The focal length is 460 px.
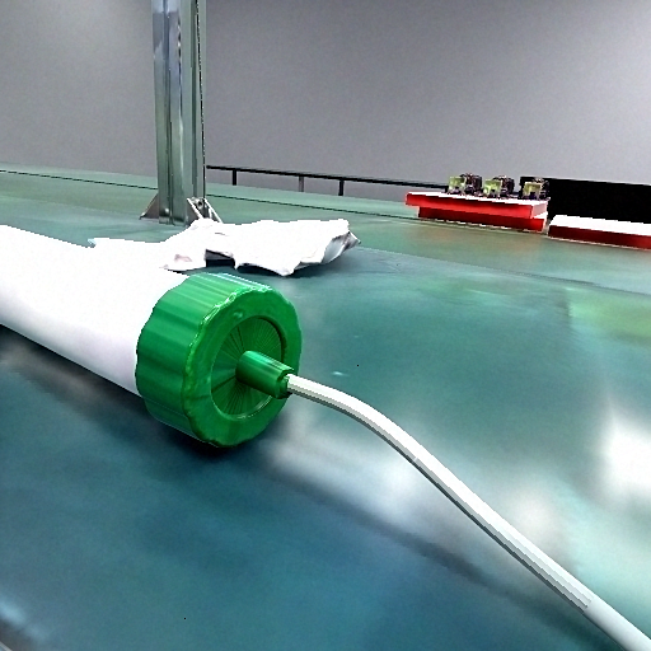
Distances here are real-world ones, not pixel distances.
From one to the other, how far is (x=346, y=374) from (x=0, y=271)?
0.453 ft

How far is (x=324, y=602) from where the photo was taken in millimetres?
90

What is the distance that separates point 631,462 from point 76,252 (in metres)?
0.20

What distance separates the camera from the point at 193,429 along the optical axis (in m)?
0.12

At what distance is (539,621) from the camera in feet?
0.29

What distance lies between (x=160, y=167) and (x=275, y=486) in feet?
1.67

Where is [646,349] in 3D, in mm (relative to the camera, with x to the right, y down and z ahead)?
(171, 13, 246)

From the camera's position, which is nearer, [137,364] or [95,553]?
[95,553]

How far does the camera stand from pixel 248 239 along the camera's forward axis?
1.286 feet

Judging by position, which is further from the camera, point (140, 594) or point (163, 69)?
point (163, 69)

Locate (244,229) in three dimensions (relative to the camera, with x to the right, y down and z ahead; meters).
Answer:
(-0.073, -0.086, 0.416)

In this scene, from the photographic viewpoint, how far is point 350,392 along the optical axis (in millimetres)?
174

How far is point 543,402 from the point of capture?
0.583 feet

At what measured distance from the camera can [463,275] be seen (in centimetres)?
39.7

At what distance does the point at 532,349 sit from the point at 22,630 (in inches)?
8.80

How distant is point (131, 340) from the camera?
0.13 metres

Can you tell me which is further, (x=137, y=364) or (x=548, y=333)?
(x=548, y=333)
